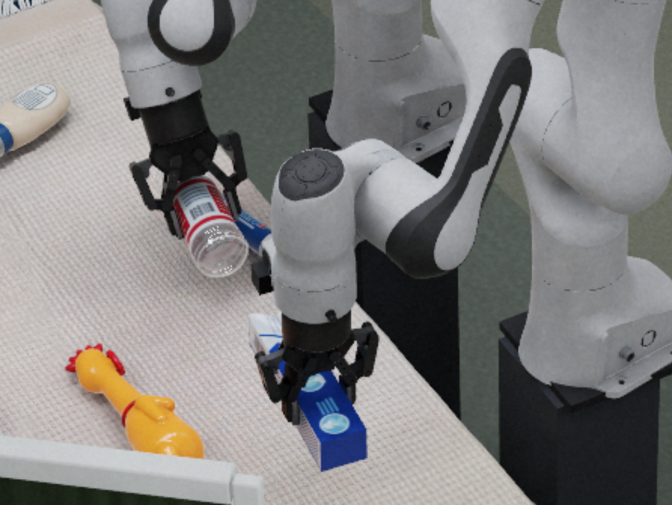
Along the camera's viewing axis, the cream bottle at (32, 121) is 4.62 m out.
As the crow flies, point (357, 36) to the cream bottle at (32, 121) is 0.44 m.
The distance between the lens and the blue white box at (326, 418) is 3.96 m.
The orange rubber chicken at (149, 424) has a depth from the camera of 4.15 m.
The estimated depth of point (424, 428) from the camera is 4.22 m.
